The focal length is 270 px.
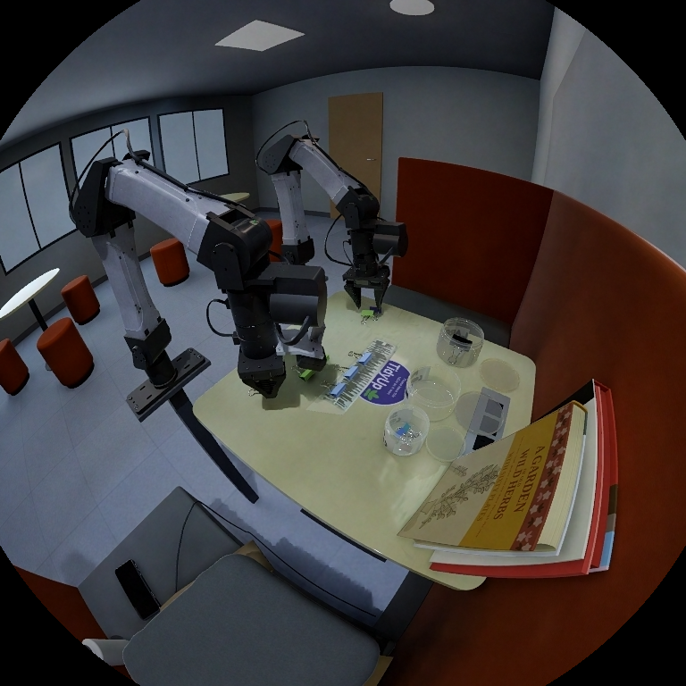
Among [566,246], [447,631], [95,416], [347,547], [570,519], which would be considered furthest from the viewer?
[95,416]

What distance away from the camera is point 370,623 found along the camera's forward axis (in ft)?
1.969

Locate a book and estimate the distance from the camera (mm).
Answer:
(489, 518), 189 mm

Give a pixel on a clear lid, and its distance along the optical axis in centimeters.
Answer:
(478, 417), 45.7 centimeters

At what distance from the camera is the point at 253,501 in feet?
3.159

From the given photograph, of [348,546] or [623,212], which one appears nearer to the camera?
[623,212]

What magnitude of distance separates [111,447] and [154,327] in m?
1.343

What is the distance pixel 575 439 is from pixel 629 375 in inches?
3.84

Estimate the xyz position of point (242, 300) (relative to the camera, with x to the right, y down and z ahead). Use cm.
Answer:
(-12.1, -5.1, 31.2)

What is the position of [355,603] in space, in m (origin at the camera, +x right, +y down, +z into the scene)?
(0.043, 0.934, 0.669)

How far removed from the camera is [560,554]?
115 millimetres

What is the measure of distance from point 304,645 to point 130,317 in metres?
0.581

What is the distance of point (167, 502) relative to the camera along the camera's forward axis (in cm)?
56.1

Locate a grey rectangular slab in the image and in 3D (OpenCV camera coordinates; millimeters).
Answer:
(471,447), at (221, 179, 414)

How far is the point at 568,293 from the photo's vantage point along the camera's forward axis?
44.6 centimetres

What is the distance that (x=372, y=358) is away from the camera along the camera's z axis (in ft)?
1.938

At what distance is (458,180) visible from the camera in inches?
37.82

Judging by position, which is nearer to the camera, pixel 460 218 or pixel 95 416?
pixel 460 218

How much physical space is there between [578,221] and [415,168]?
808 mm

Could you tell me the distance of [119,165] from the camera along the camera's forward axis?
0.206 meters

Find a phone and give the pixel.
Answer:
[135,573]
